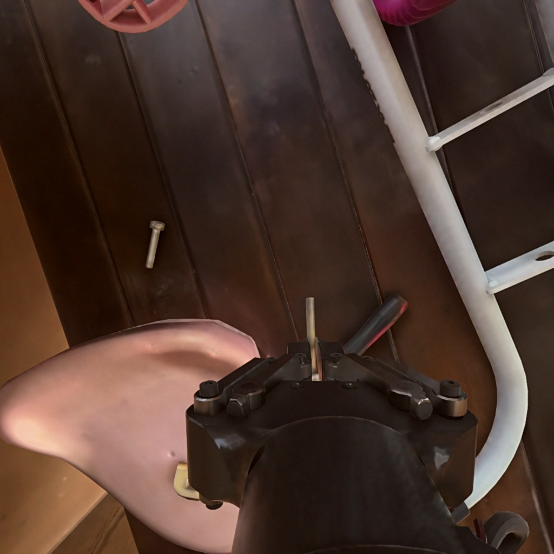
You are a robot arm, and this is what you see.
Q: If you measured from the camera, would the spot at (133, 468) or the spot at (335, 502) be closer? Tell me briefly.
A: The spot at (335, 502), I think.
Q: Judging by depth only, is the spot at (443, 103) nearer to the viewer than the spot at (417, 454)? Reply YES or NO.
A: NO
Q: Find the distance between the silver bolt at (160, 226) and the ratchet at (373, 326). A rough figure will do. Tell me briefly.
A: They're about 20 centimeters apart.
